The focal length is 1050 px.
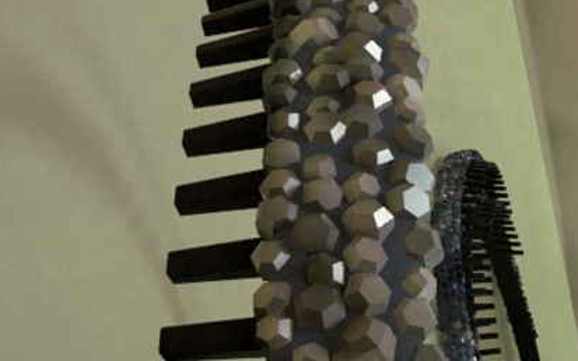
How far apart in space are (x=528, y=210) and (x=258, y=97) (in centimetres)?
58.8

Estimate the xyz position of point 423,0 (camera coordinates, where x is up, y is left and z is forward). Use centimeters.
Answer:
(7.5, -5.6, 43.8)

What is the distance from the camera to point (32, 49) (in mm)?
146

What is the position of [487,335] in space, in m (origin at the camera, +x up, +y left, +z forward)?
(-0.052, -0.067, 0.358)

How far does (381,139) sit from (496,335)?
11.93 inches

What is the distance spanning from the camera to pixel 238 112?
8.52 inches

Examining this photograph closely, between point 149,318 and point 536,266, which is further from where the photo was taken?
point 536,266

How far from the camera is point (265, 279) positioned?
0.204ft

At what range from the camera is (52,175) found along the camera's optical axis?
0.14 meters

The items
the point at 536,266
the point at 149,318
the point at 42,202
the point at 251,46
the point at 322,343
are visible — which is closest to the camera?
the point at 322,343

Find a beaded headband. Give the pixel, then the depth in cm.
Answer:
(365,86), 6.9 cm

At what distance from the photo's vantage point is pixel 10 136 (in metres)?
0.14

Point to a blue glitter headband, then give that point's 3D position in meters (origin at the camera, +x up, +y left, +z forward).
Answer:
(463, 171), at (0.003, -0.064, 0.383)

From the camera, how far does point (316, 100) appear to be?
0.223 ft

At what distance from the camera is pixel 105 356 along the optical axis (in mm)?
150

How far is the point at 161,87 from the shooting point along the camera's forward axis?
0.602 feet

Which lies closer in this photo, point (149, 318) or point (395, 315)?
point (395, 315)

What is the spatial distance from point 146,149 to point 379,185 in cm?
11.4
